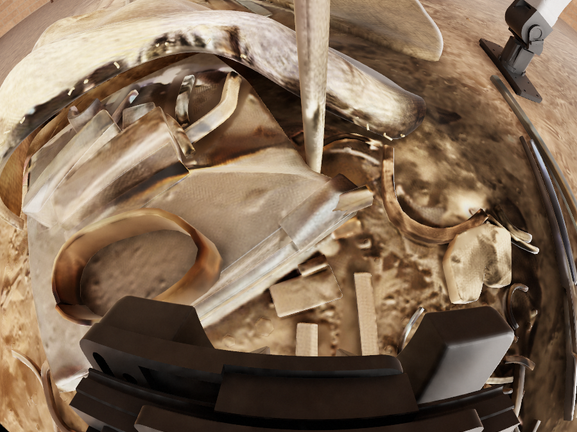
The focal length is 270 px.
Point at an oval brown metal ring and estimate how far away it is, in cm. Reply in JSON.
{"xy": [78, 242], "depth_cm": 12.3}
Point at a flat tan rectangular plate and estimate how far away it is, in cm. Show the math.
Location: (292, 299)
Edge pixels: (273, 303), (336, 281)
Size in pixels = √((336 − 273)² + (303 − 281)²) = 67 px
True size ≈ 5.1 cm
Distance from the camera = focal length × true size / size in pixels = 270 × 5.1 / 67 = 20.6 cm
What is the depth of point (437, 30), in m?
0.41
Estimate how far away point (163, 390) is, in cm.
4.0
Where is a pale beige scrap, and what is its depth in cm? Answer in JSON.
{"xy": [468, 264], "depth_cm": 19.8}
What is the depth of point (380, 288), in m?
0.21
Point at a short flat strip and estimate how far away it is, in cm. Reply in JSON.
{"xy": [309, 335], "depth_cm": 18.3}
